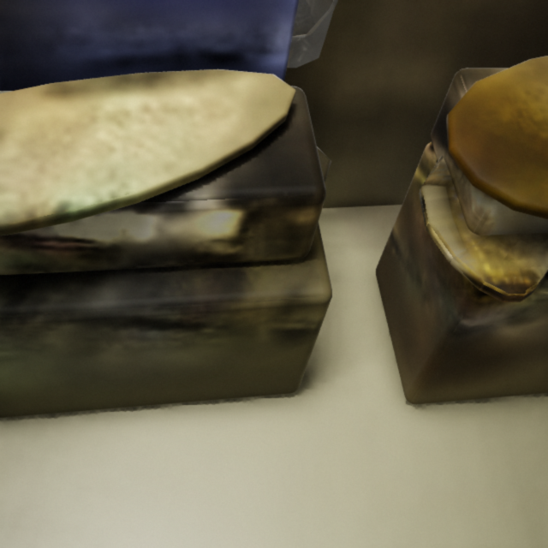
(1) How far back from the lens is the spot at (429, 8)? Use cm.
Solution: 26.8 cm
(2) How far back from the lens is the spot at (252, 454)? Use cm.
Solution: 29.4 cm
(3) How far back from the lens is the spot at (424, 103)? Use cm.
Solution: 30.6 cm
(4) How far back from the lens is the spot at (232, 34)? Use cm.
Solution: 23.1 cm
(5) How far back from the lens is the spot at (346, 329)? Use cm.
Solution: 32.5 cm
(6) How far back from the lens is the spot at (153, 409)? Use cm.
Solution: 29.8 cm
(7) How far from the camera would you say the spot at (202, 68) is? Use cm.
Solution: 24.0 cm
